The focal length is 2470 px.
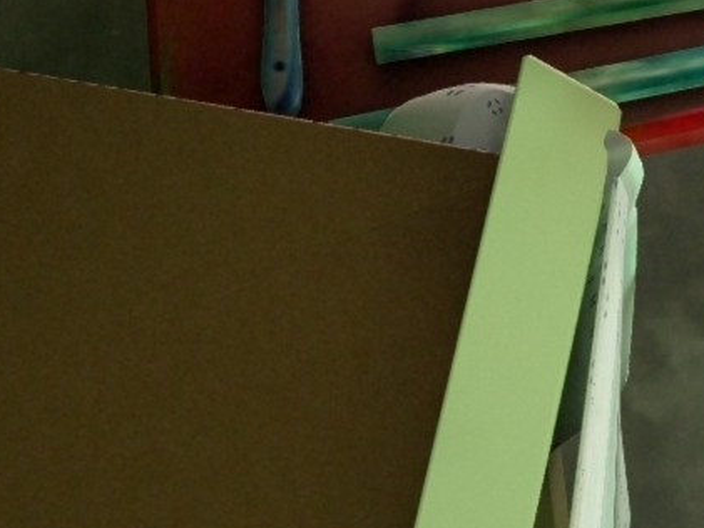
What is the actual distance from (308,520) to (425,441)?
76 mm

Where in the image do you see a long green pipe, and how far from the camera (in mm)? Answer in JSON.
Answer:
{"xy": [510, 24], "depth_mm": 1697}

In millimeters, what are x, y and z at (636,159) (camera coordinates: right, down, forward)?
(168, -62, 1452)

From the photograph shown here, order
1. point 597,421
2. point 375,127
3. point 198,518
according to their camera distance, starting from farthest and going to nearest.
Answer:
point 375,127, point 597,421, point 198,518

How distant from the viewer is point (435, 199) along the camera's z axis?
1376 mm

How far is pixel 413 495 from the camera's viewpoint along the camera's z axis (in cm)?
132.4

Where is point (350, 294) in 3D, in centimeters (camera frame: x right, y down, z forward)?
(-0.1, 1.7, 136.3)

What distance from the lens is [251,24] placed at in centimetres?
174.5

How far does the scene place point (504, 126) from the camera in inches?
54.90

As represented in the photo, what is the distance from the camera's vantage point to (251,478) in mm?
1337

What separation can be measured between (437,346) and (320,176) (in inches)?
4.75

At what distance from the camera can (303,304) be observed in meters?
1.365

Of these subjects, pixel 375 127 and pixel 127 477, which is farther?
pixel 375 127

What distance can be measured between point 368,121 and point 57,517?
44.8cm

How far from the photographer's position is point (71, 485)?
4.417ft

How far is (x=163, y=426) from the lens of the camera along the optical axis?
53.19 inches

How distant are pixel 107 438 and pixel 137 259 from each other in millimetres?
103

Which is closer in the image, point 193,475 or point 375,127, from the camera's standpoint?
point 193,475
